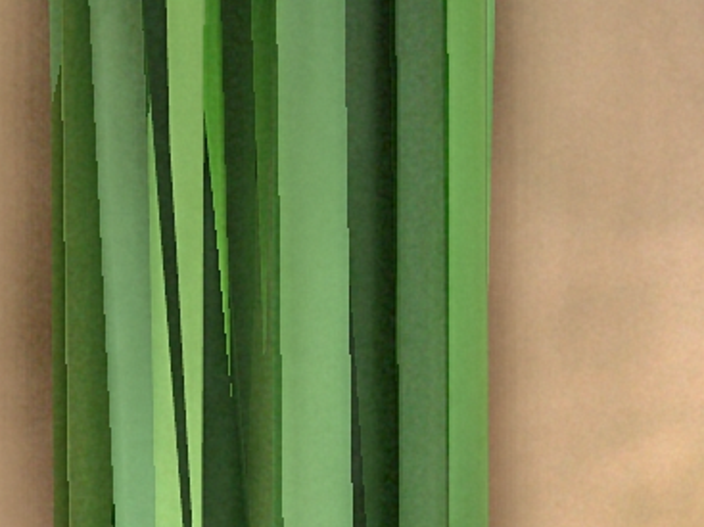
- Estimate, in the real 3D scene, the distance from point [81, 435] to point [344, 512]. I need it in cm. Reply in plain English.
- Approximately 2.4 centimeters.
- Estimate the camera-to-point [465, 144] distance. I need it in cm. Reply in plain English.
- 8.6 centimeters or so.
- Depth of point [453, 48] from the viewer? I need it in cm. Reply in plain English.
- I'd estimate 8.5 centimeters.
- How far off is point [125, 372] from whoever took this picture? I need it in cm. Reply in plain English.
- The depth is 8.2 centimeters.
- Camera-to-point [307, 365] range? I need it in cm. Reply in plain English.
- About 8.0 centimeters from the camera.
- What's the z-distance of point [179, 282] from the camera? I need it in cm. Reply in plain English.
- The depth is 8.0 centimeters.
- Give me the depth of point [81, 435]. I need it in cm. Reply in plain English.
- That's 8.7 centimeters.
